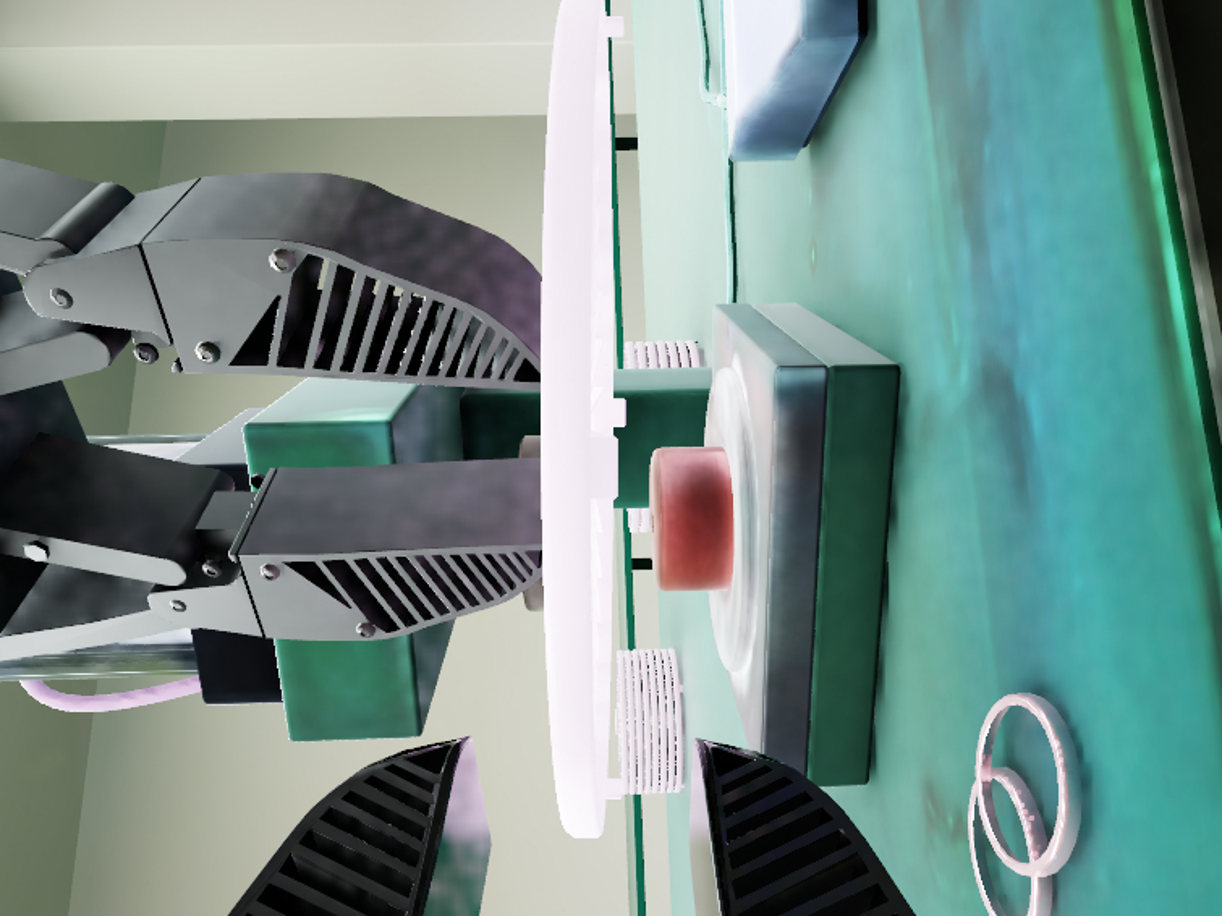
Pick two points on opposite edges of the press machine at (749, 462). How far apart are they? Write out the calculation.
Physical size ≈ 13.1 cm
Edges: (732, 690), (762, 304)
Size in the image = √((762 - 732)² + (690 - 304)²) = 387 px
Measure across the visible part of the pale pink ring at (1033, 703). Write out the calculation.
Physical size ≈ 3.1 cm
Edges: (1029, 692), (1029, 875)
Size in the image = 875 - 692 = 183 px
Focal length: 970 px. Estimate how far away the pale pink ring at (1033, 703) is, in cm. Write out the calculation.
Depth = focal length · physical size / size in the image = 970 · 3.1 / 183 = 16.4 cm
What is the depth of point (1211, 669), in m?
0.13
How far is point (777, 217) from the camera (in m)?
0.40
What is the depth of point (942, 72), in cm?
21.3
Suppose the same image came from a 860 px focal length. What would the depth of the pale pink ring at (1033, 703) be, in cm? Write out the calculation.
Depth = focal length · physical size / size in the image = 860 · 3.1 / 183 = 14.6 cm
